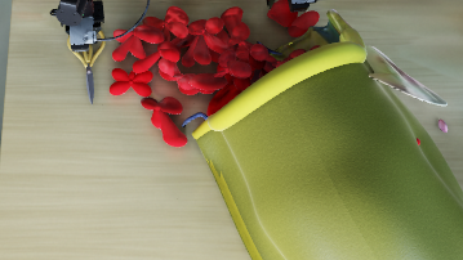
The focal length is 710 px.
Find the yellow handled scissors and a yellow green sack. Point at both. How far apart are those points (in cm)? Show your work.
Yellow handled scissors: pixel (89, 86), depth ~ 170.7 cm
Yellow green sack: pixel (303, 170), depth ~ 139.3 cm
Gap across the image ~ 48.3 cm
Depth gap = 170.7 - 139.3 = 31.4 cm
Straight-line distance = sqrt(gap across the image**2 + depth gap**2) = sqrt(48.3**2 + 31.4**2) = 57.6 cm
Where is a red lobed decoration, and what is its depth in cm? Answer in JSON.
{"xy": [173, 72], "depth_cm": 169.0}
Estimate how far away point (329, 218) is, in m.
1.358
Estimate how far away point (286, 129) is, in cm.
141.9
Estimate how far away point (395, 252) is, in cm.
133.3
